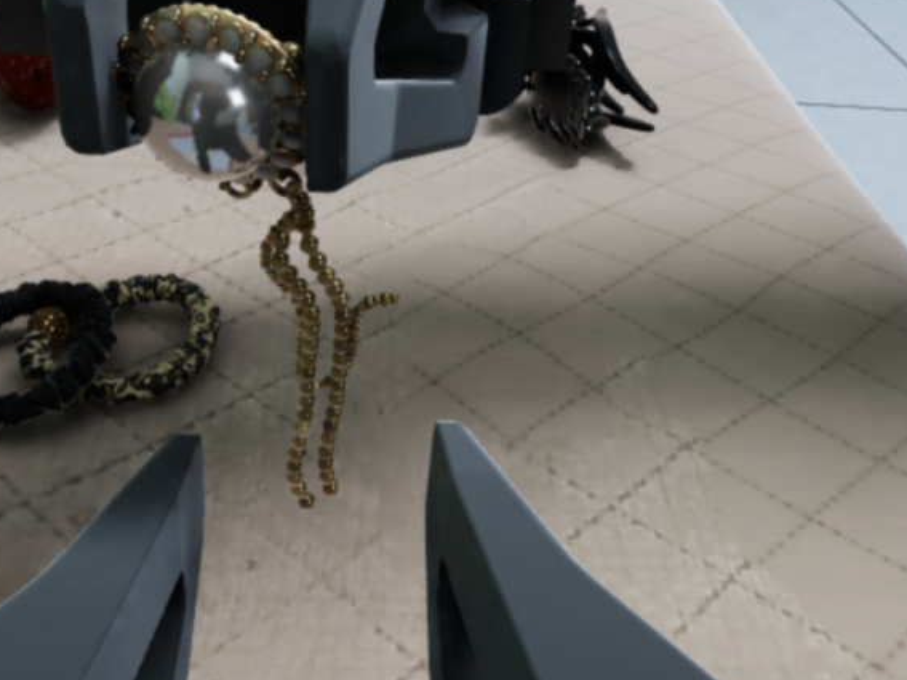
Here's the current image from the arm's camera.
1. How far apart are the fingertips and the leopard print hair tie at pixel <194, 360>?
around 8.0 inches
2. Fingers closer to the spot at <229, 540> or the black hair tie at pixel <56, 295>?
the spot at <229, 540>
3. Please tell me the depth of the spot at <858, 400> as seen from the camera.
around 12.4 inches
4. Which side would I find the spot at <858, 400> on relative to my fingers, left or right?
right
